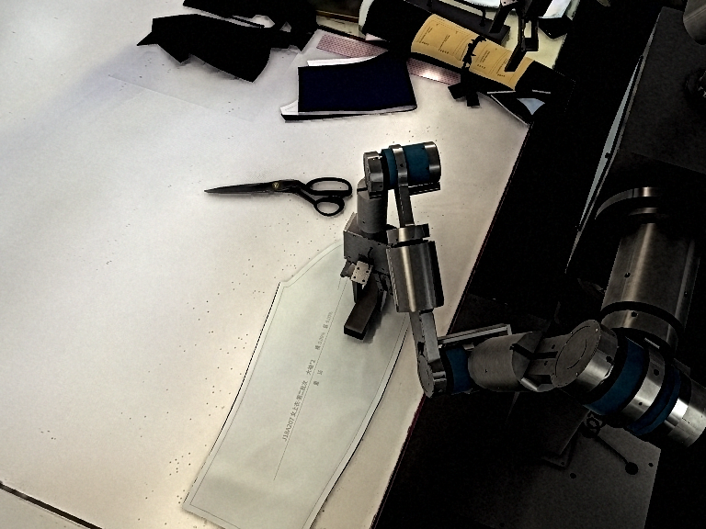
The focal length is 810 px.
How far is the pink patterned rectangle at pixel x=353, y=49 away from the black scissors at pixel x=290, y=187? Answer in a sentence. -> My estimate is 0.43 meters.
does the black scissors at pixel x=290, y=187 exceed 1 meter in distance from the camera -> yes
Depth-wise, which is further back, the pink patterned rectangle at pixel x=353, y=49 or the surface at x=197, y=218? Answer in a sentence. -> The pink patterned rectangle at pixel x=353, y=49 lies farther out.
